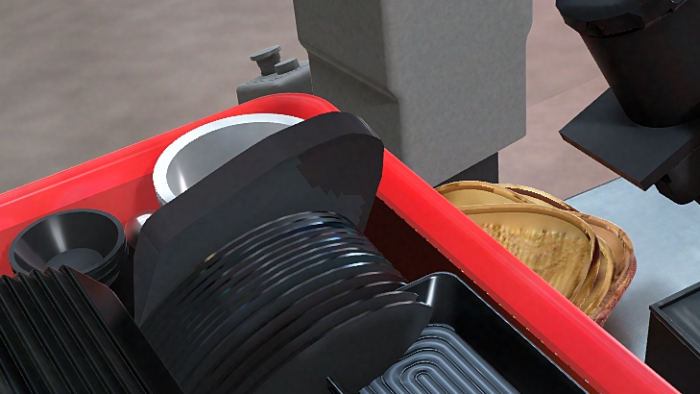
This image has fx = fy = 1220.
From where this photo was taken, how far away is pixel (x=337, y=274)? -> 66 centimeters.
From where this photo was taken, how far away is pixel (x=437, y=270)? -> 73 centimeters.
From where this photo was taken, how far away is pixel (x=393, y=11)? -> 108 centimeters.
